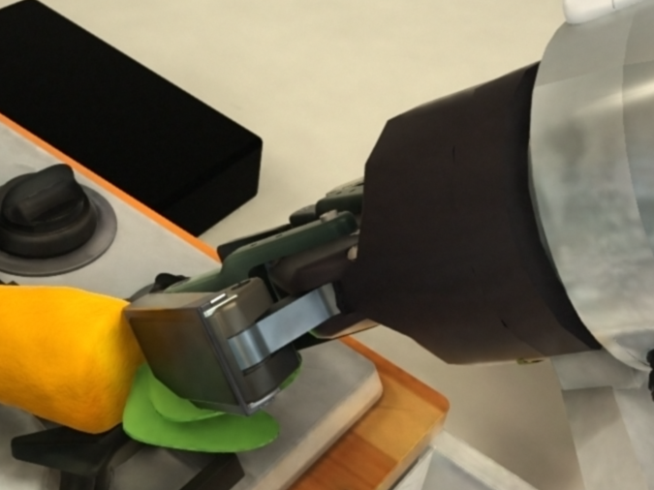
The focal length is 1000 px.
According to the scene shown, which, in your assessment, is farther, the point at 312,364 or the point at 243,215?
the point at 243,215

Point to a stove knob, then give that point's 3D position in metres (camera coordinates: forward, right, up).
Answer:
(56, 214), at (0.386, -0.104, 0.012)

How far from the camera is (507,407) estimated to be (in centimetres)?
113.9

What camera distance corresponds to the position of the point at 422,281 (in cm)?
24.2

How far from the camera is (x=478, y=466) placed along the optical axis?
1.225 ft

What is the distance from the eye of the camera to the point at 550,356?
248 millimetres

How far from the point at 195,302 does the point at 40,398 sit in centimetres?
6.4

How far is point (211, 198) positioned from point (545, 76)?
1064 mm

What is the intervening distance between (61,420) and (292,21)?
151.6 cm

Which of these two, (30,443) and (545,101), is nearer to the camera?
(545,101)

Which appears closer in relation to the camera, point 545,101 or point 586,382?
point 545,101

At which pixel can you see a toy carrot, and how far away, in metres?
[7,338], 0.288 metres

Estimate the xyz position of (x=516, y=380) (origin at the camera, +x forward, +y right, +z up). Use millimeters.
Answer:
(1173, 223, -159)

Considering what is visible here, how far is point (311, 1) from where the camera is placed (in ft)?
5.927

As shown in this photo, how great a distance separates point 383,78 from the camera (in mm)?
1639

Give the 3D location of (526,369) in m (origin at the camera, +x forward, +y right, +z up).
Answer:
(1.188, 0.238, -0.148)

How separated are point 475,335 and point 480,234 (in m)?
0.030

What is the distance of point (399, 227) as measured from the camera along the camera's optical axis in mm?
244

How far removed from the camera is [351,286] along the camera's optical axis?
0.258 meters
